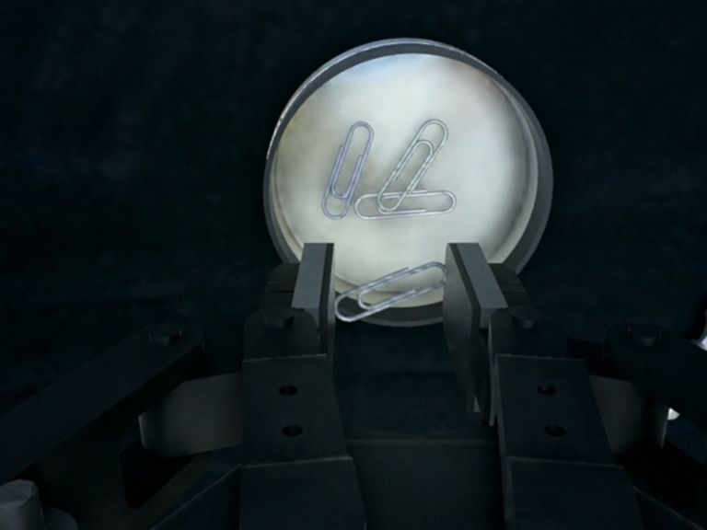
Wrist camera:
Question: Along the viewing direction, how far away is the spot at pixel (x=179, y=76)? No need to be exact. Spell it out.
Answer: Nineteen centimetres

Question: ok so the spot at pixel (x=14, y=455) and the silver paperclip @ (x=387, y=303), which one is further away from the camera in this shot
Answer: The silver paperclip @ (x=387, y=303)

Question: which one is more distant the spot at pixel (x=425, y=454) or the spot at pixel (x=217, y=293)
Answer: The spot at pixel (x=217, y=293)

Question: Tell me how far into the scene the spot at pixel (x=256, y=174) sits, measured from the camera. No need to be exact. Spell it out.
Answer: Twenty centimetres

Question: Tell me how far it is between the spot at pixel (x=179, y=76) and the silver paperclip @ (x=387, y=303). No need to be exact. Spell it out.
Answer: Eight centimetres

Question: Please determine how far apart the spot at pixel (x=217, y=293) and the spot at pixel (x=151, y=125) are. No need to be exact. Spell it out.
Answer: Five centimetres

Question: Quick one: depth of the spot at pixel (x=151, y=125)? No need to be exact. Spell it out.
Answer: Twenty centimetres

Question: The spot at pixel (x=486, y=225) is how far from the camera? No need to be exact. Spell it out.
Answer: Twenty-one centimetres

